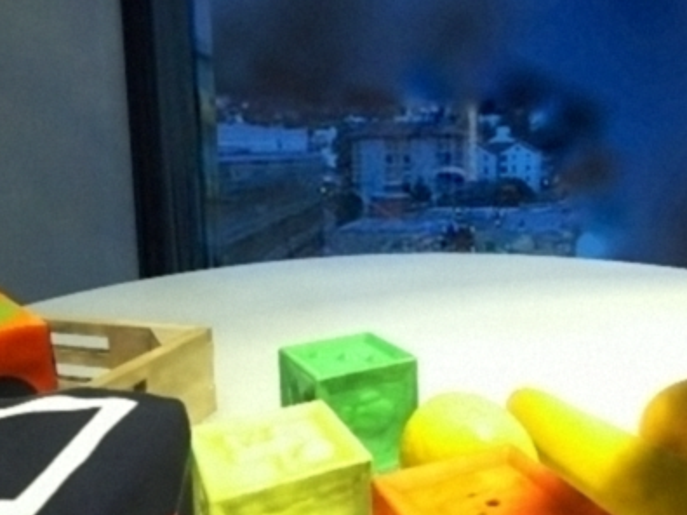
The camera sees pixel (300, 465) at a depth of 20.5 cm.
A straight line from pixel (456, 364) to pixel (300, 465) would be 24.7 cm long.
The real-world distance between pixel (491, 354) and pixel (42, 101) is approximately 92.0 cm.
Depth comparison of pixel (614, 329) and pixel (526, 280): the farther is pixel (526, 280).
